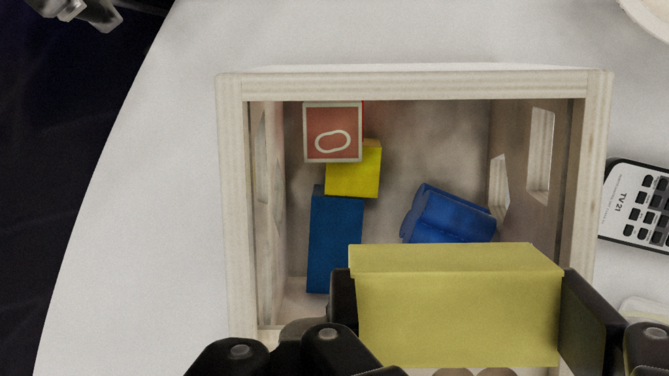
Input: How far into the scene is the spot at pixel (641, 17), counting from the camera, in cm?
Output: 26.4 centimeters
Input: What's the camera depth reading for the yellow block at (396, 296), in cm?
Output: 15.5 centimeters
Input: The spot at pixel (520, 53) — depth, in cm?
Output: 32.7 centimeters
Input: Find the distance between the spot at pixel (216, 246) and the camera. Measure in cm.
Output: 35.9 centimeters
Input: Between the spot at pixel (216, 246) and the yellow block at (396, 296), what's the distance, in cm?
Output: 22.5 centimeters
